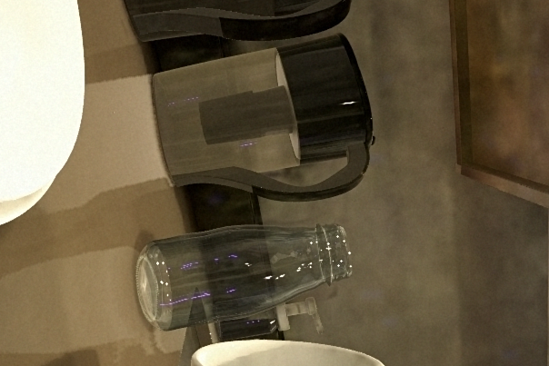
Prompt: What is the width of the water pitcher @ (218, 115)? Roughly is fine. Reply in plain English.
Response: It's about 24 cm across.

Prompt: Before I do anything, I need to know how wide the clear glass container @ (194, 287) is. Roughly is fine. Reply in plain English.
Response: About 7 cm, judging by the image.

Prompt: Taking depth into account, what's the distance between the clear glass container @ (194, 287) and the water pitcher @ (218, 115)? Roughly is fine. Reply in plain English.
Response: Approximately 26 cm.

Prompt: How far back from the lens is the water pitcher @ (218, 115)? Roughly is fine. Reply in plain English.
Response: Maybe 52 cm.

